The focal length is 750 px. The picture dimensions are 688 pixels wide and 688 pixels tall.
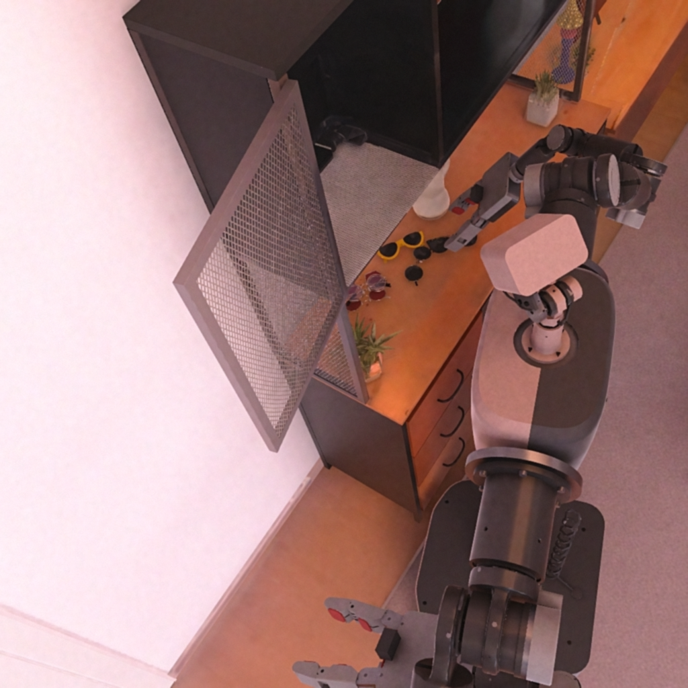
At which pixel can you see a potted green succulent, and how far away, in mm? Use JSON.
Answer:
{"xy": [365, 352], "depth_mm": 1846}

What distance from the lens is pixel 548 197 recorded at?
4.304ft

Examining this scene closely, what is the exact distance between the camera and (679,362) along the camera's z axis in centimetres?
267.8

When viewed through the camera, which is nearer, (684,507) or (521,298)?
(521,298)

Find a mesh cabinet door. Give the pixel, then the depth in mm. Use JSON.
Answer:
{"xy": [208, 234], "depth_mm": 909}

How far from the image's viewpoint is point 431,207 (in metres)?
2.088

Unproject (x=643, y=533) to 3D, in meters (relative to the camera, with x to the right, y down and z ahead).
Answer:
(0.956, 0.605, 2.394)

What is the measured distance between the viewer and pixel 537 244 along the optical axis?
0.937 m

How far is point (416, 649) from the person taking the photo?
1.168m

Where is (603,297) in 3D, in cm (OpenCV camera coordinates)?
(38.3, -6.9, 111.1)

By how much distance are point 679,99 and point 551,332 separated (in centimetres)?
281.0

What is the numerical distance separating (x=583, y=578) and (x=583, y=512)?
0.190m

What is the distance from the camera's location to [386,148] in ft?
5.481

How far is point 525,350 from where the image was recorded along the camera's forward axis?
1.083 metres

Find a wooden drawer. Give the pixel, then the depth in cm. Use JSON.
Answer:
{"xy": [439, 470], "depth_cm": 239.3}

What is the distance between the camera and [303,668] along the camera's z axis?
1.221 metres

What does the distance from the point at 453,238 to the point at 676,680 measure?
4.701 ft

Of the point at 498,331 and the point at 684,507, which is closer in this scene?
the point at 498,331

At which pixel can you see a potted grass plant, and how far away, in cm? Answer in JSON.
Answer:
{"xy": [543, 107], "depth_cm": 221.0}

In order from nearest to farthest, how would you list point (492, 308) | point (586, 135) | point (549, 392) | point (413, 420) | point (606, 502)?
point (549, 392) < point (492, 308) < point (586, 135) < point (413, 420) < point (606, 502)

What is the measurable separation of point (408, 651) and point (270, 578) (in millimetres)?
1405
